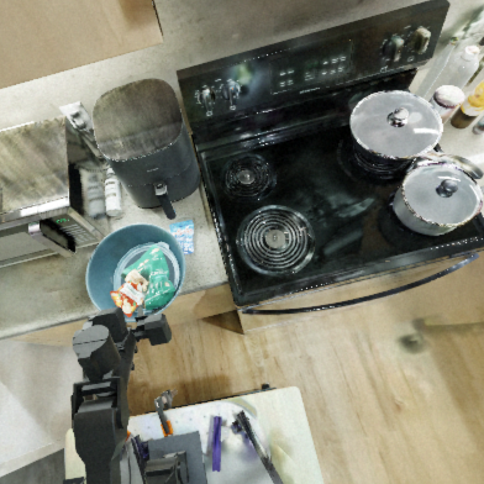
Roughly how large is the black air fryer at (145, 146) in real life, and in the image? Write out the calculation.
True size ≈ 29.9 cm
Opposite edges: (124, 84), (157, 181)
Size in the image = √((157 − 124)² + (181 − 84)²) = 102 px
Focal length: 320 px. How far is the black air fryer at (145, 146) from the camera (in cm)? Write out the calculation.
Distance from the camera = focal length × true size ÷ size in the image = 320 × 29.9 ÷ 102 = 93.8 cm
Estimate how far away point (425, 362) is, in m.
1.625
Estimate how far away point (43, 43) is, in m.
0.540
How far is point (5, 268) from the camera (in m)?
1.127
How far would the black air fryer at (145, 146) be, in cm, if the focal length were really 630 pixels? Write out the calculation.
Distance from the camera = focal length × true size ÷ size in the image = 630 × 29.9 ÷ 102 = 184.7 cm
